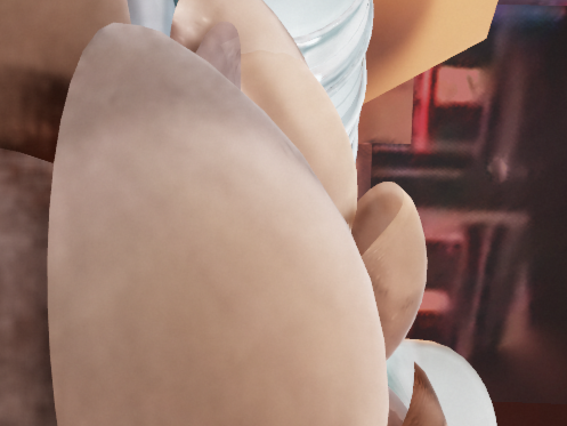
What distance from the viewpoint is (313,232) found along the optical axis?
0.431ft

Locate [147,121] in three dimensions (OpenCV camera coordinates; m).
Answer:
(-0.015, -0.010, 0.114)

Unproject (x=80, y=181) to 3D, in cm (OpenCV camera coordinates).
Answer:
(-2.0, -0.3, 10.5)

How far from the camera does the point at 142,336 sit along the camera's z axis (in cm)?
10.3

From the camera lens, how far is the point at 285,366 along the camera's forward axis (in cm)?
11.7

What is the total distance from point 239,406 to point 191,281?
14mm

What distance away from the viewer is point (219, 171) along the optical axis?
119 mm

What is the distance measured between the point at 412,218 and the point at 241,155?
290 millimetres

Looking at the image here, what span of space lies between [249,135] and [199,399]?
3.7 centimetres

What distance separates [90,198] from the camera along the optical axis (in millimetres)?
105

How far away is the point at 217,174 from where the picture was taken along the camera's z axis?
4.66 inches

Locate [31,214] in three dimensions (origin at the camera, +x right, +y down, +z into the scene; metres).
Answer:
(-0.034, 0.000, 0.142)

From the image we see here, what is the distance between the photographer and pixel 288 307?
0.120 metres

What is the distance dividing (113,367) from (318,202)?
46 mm

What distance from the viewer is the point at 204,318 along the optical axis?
10.9 centimetres

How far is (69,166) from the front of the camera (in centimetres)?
10.5
